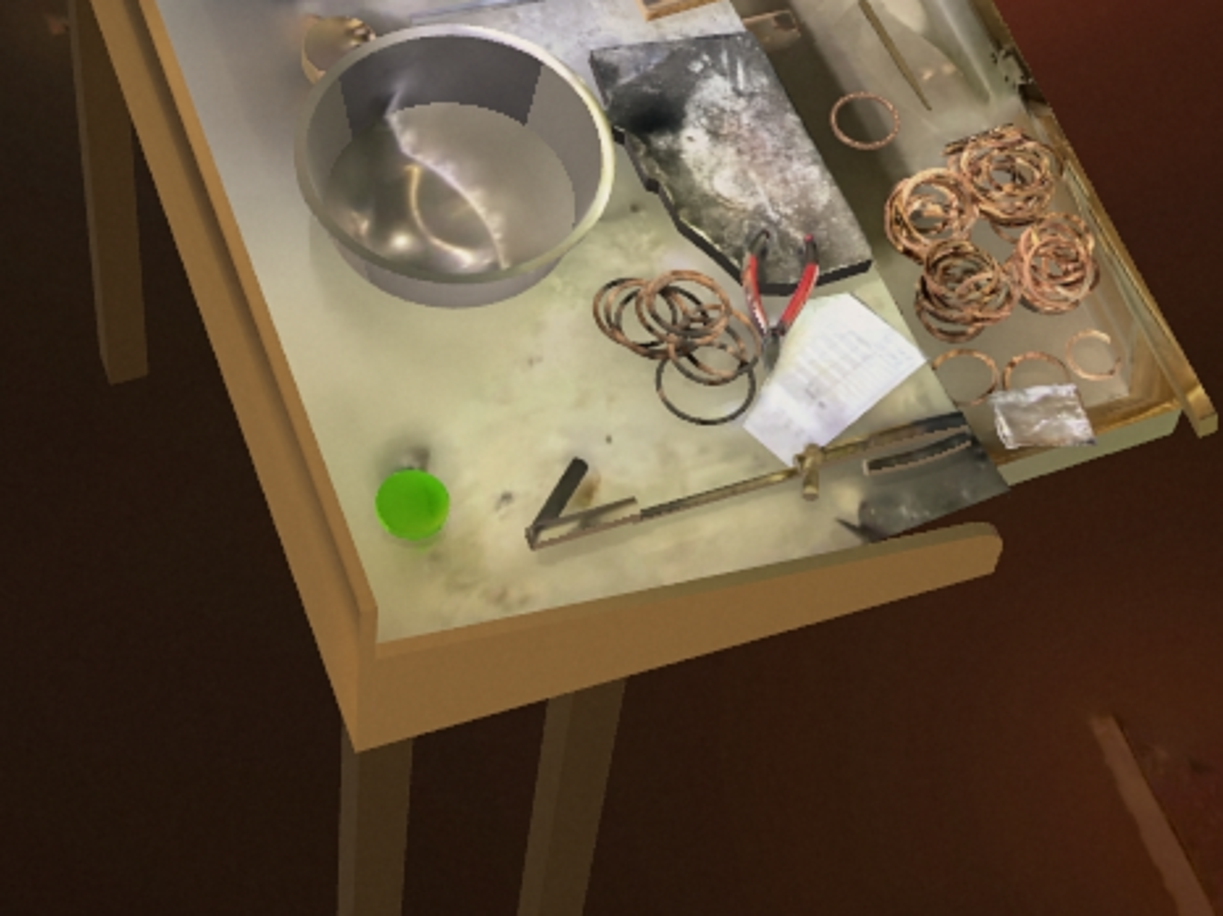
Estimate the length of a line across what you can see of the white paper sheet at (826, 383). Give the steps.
Physical span ≈ 8.2 cm
Edge pixels: (784, 341), (860, 417)
Apparent span = √((860 − 784)² + (417 − 341)²) = 107 px
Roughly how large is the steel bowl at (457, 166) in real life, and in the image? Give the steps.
Physical span ≈ 22.9 cm
Edge pixels: (346, 263), (554, 55)
Apparent span = √((554 − 346)² + (263 − 55)²) = 294 px
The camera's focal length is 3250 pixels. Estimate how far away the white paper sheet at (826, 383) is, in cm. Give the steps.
Depth = focal length × physical span / apparent span = 3250 × 8.2 / 107 = 249.1 cm
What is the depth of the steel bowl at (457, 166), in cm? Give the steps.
Depth = focal length × physical span / apparent span = 3250 × 22.9 / 294 = 253.1 cm
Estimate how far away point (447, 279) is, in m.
2.33
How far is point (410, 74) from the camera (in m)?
2.47
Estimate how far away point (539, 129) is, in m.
2.48
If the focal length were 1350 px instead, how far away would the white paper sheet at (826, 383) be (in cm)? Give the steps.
Depth = focal length × physical span / apparent span = 1350 × 8.2 / 107 = 103.5 cm
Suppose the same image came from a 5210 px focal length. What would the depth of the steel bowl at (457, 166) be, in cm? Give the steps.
Depth = focal length × physical span / apparent span = 5210 × 22.9 / 294 = 405.8 cm
